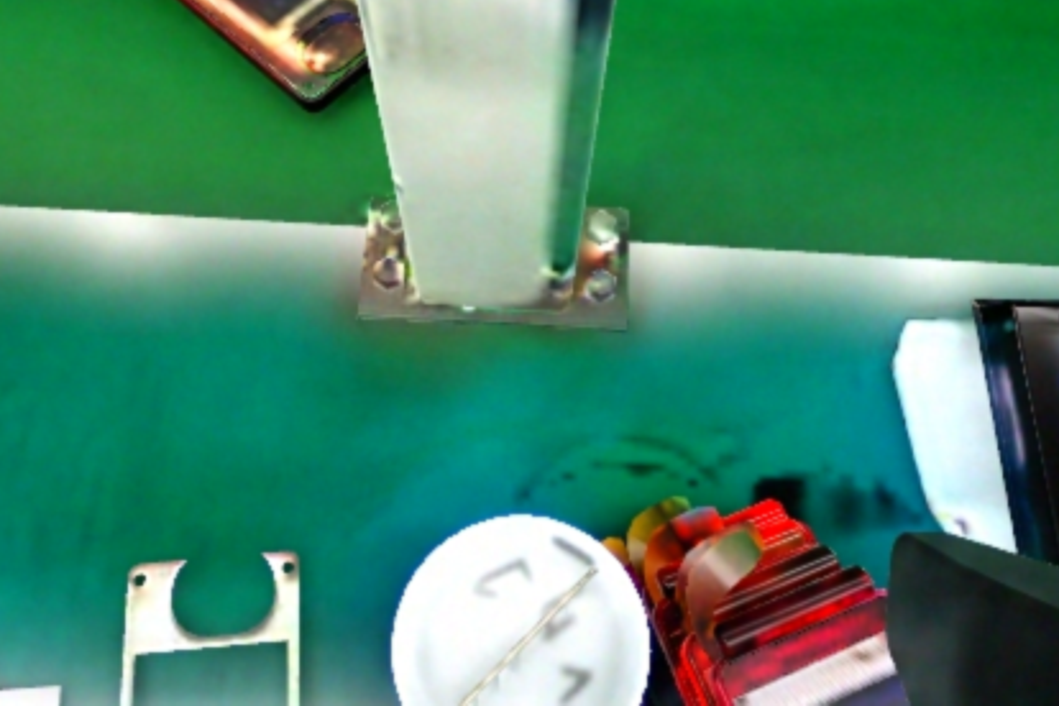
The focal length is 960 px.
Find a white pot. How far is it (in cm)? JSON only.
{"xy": [474, 610], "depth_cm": 25.0}
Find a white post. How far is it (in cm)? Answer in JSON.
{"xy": [456, 88], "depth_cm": 20.8}
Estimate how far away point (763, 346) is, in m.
0.320
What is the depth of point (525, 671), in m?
0.245
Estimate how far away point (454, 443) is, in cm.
30.4
